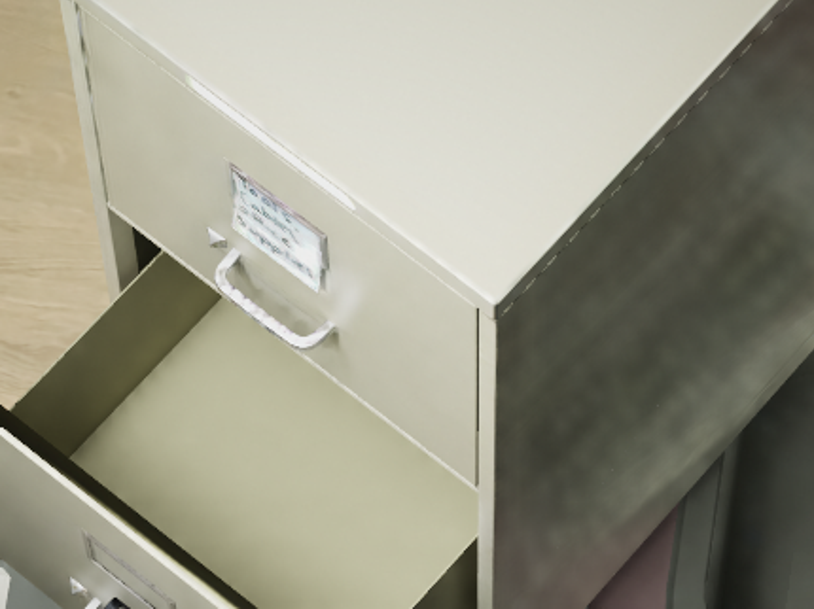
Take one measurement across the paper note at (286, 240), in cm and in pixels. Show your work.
Actual span ~ 7.8 cm
Edge pixels: (234, 200), (321, 267)
Span in pixels = sqrt((321 - 234)**2 + (267 - 200)**2) = 110 px
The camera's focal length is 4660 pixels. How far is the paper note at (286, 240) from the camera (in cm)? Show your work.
Distance = focal length * actual span / span in pixels = 4660 * 7.8 / 110 = 330.4 cm
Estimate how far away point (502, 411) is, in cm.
315.4
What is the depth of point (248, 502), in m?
3.599
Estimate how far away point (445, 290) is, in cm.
302.8
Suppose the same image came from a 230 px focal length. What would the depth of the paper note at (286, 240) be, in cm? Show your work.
Distance = focal length * actual span / span in pixels = 230 * 7.8 / 110 = 16.3 cm
